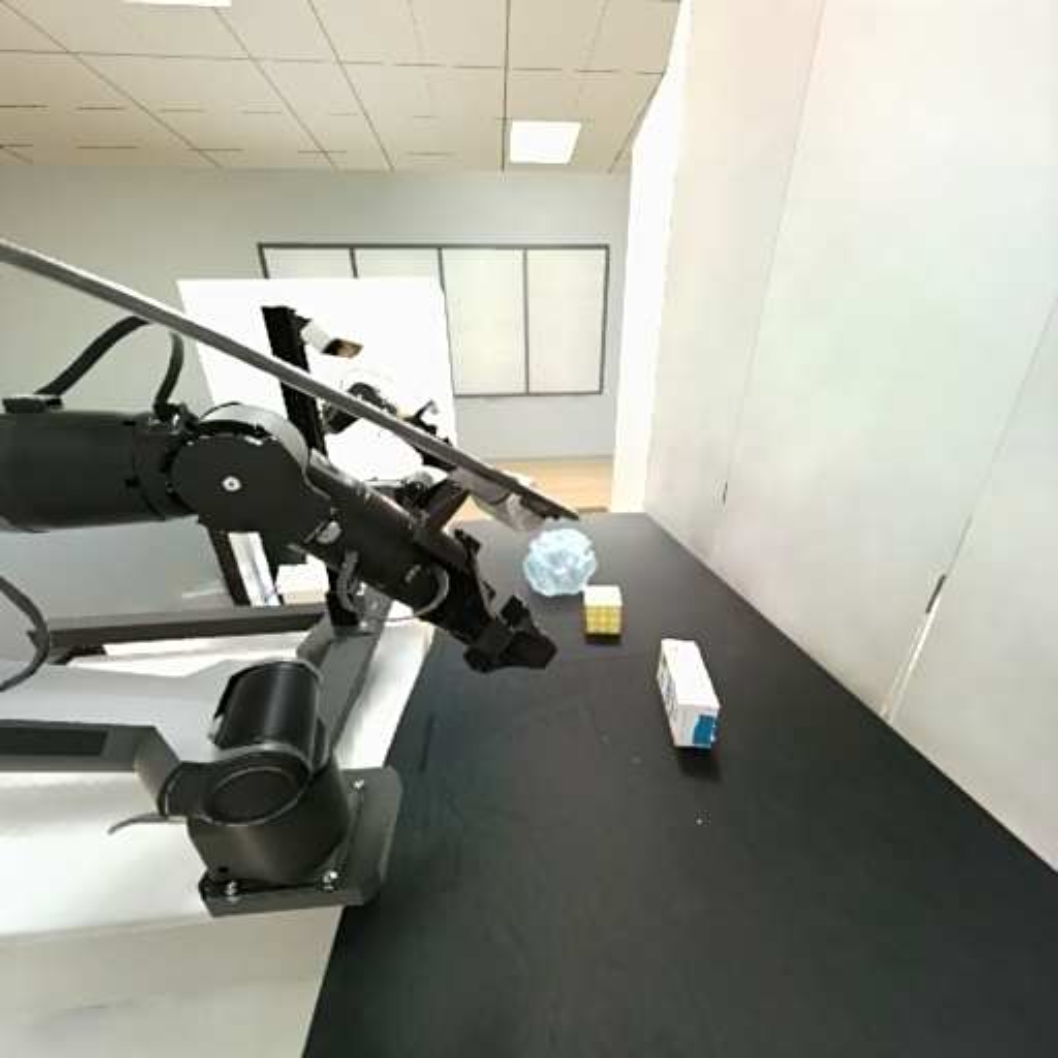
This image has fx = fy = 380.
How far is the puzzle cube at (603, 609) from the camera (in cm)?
62.5
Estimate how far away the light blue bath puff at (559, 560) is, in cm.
76.0
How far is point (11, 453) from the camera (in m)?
0.158
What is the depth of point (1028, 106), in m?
0.323
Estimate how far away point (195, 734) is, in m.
0.230
